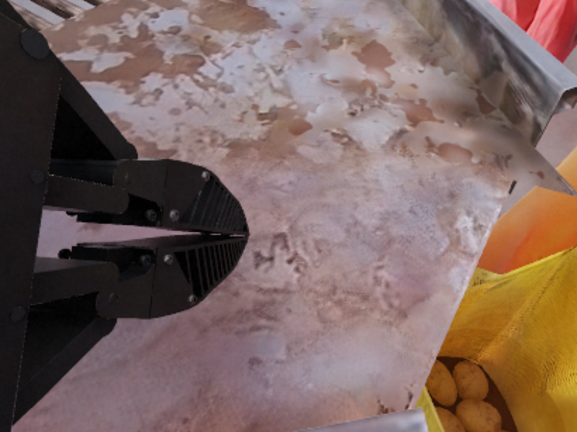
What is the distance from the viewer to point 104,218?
0.416ft

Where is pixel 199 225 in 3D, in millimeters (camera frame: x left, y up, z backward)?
(28, -3, -151)

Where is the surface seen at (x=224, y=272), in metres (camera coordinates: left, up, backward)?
(0.022, -0.024, -0.173)

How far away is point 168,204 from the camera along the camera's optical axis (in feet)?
0.442

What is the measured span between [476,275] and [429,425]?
12.7 centimetres

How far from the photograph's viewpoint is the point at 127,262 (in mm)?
133

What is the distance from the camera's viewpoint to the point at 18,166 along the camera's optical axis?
7.9 cm

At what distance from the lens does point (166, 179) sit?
133mm

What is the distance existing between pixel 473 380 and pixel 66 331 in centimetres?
58.2

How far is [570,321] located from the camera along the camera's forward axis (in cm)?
32.7

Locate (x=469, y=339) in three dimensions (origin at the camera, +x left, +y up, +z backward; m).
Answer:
(-0.277, -0.186, -0.515)

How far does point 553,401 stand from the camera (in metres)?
0.396

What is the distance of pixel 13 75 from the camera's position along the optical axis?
0.250 ft

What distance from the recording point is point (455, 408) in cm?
54.5

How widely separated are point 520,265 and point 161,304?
53.7 cm
